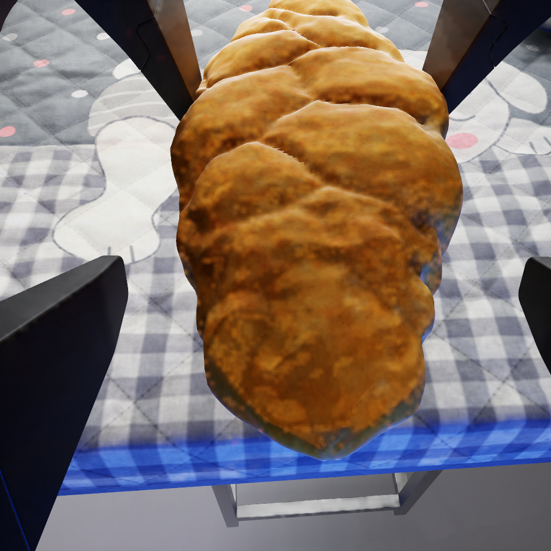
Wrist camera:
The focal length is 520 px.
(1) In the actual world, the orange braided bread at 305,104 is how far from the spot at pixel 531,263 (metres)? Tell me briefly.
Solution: ~0.077 metres
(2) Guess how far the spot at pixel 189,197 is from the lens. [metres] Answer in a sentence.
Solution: It's roughly 0.134 metres from the lens.
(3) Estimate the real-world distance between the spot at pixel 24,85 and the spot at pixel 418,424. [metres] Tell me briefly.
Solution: Around 0.298 metres.
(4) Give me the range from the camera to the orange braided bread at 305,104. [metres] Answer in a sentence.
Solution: It's 0.149 metres away.
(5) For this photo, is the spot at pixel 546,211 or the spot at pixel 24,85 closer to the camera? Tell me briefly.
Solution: Looks like the spot at pixel 546,211.
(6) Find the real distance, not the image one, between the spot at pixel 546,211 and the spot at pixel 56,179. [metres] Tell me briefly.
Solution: ~0.249 metres
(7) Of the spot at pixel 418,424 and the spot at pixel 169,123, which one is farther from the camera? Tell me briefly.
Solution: Farther: the spot at pixel 169,123
